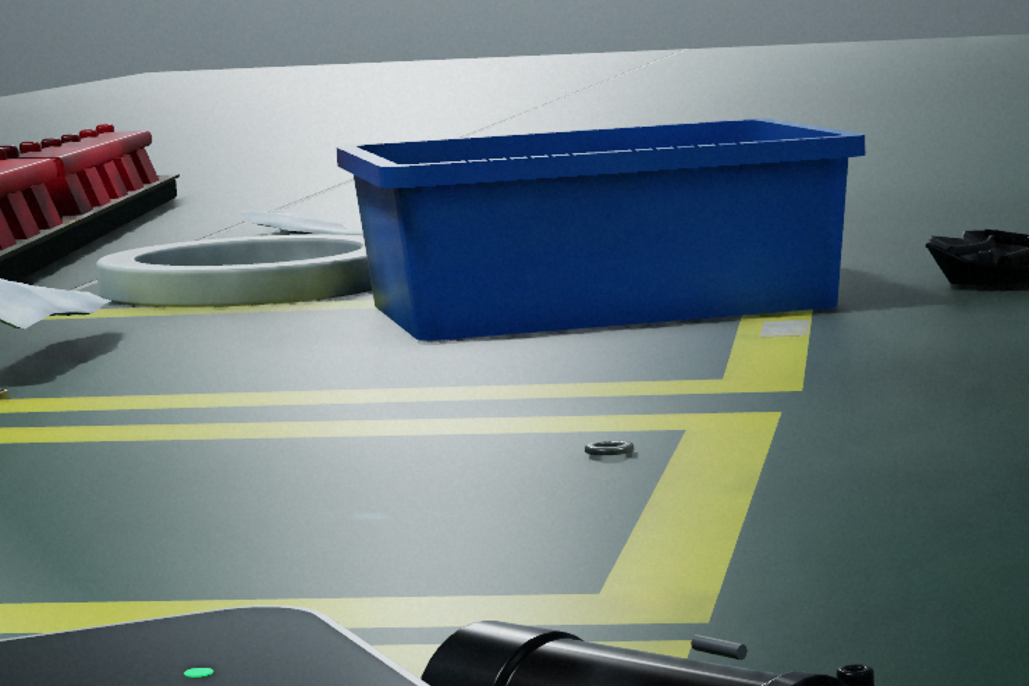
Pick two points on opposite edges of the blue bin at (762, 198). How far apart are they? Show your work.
Physical span ≈ 14.3 cm
Edge pixels: (364, 244), (843, 213)
Span in pixels = √((843 - 364)² + (244 - 213)²) = 480 px
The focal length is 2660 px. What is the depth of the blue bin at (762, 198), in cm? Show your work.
Depth = focal length · physical span / span in pixels = 2660 · 14.3 / 480 = 79.2 cm
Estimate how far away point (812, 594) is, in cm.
43.8
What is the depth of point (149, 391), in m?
0.687
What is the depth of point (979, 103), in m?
1.699
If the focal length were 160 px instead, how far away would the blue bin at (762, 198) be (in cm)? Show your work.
Depth = focal length · physical span / span in pixels = 160 · 14.3 / 480 = 4.8 cm
